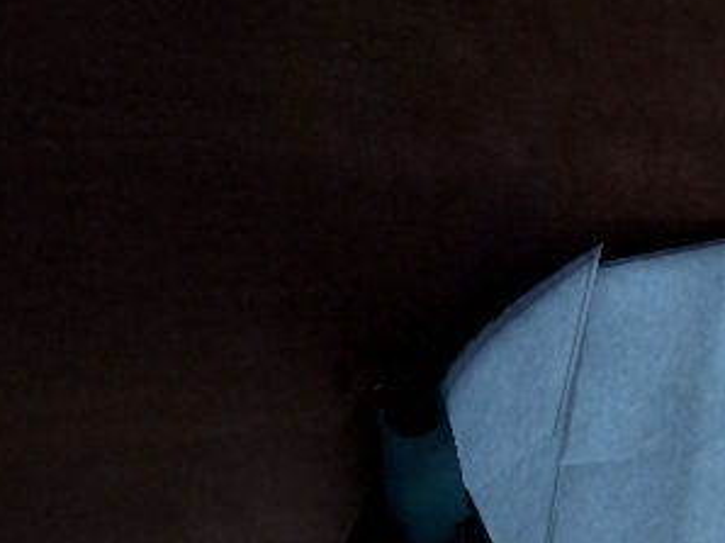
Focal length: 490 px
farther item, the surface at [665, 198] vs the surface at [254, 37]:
the surface at [665, 198]
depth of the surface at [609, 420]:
0.138 metres
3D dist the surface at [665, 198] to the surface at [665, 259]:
0.023 metres
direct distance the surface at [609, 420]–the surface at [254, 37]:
0.142 metres
